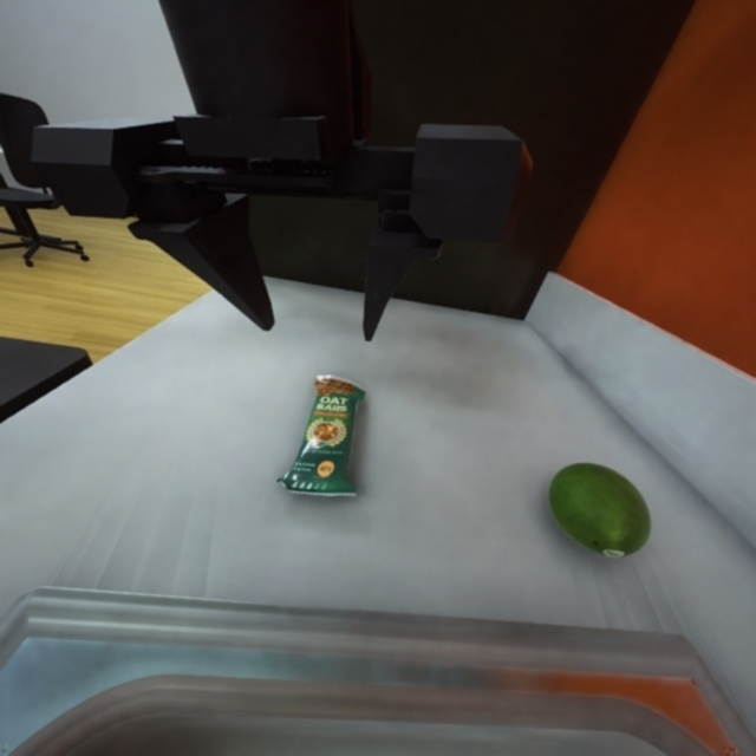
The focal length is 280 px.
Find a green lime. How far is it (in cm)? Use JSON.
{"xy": [580, 494], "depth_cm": 18.7}
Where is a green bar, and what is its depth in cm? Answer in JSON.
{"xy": [324, 425], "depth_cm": 22.6}
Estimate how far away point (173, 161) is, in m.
0.120
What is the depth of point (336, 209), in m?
0.491
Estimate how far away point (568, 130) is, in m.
0.426
